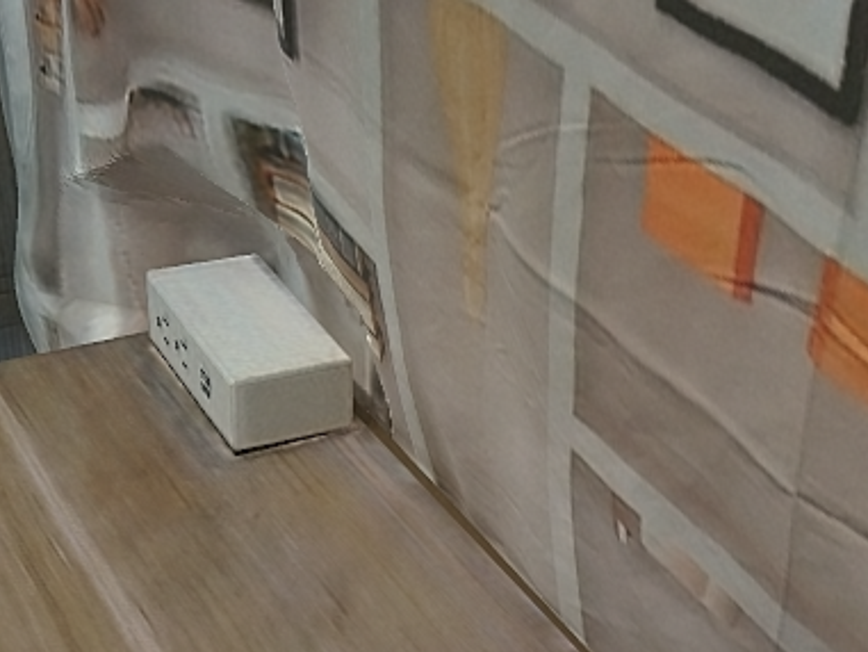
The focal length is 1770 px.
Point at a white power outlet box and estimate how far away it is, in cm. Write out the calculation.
Pixel: (215, 320)
Endpoints: (189, 393), (304, 306)
Apparent span = √((304 - 189)² + (393 - 306)²) = 144 px
Real span ≈ 8.1 cm
Distance from the camera = focal length · real span / apparent span = 1770 · 8.1 / 144 = 99.6 cm
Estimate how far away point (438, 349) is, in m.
0.83
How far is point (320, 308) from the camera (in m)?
1.04
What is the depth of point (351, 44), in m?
0.81
